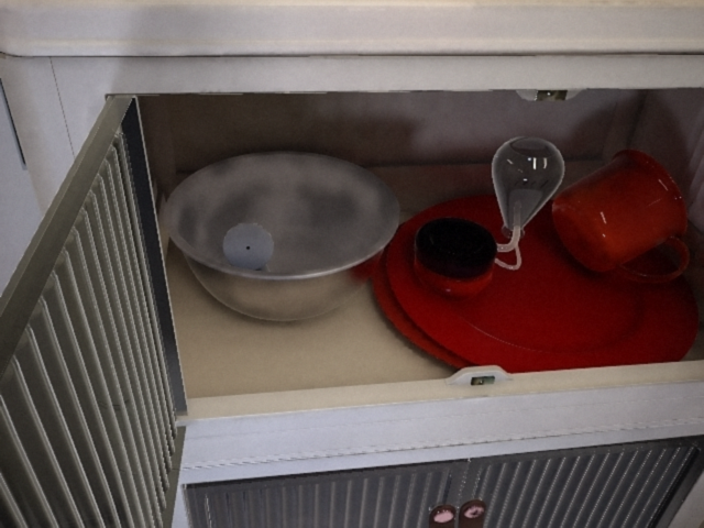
Checking: how far is the clear teardrop-shaped container located at (x=515, y=167) from my camera right now? (in centimeters) Number only.
=> 55.0
Estimate the distance from the camera to the small red pot located at (x=461, y=288). (in centimeters) Number only.
=> 50.9
How far is the red mug located at (x=628, y=210) from where the picture was taken? (in centimeters) Number only.
=> 50.9
Of the metal bowl located at (x=353, y=215) and the small grey disc located at (x=253, y=254), which has the smaller depth?
=> small grey disc
Could you check which is nearer to the camera, the dark round lid located at (x=444, y=240) or the surface at (x=204, y=399)?
=> surface at (x=204, y=399)
Roughly how far is the metal bowl located at (x=353, y=215) from the dark round lid located at (x=444, y=240) in the actual scene? (in centimeters) Number only.
=> 9.2
